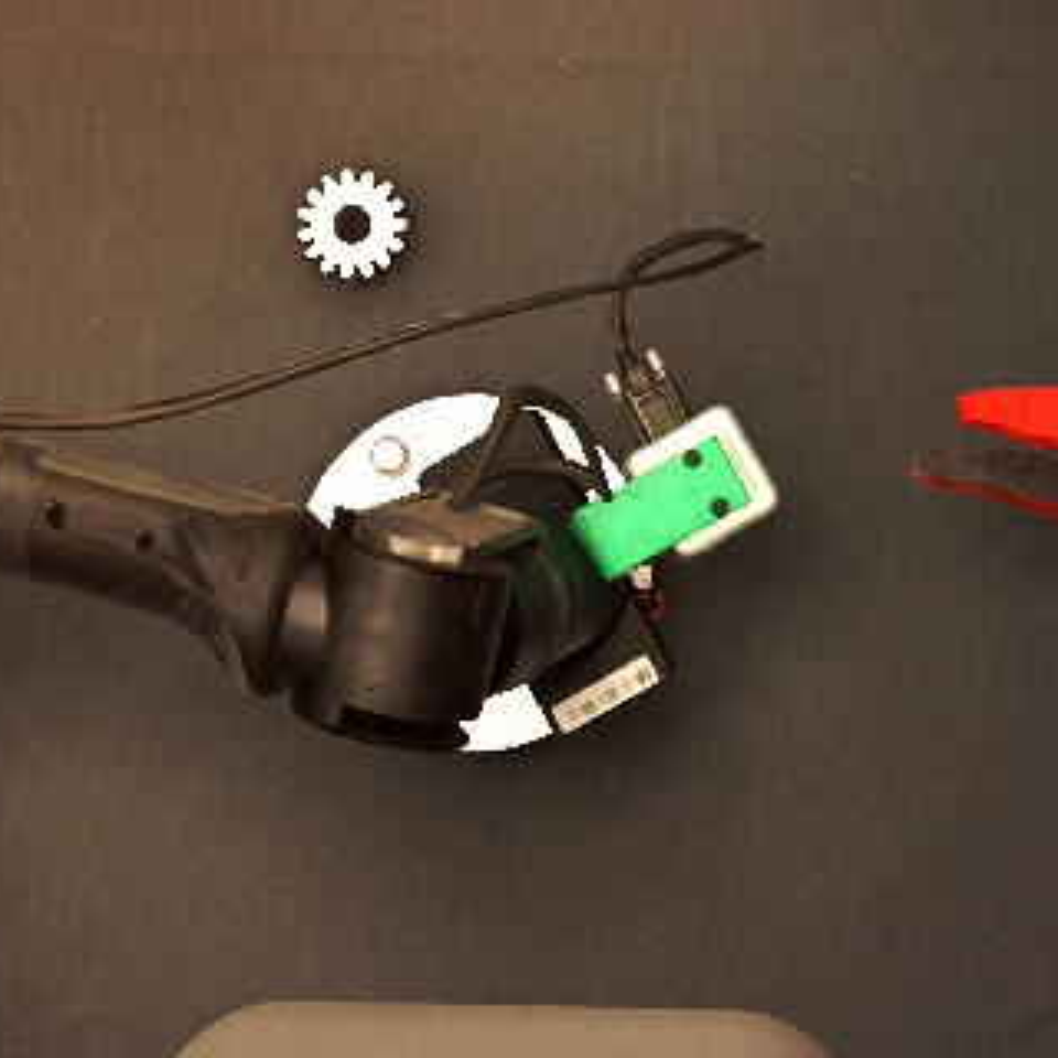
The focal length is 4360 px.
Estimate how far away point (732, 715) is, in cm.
168.3
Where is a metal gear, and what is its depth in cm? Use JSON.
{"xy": [322, 213], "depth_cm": 167.1}
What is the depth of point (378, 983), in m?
1.681
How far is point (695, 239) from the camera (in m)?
1.509
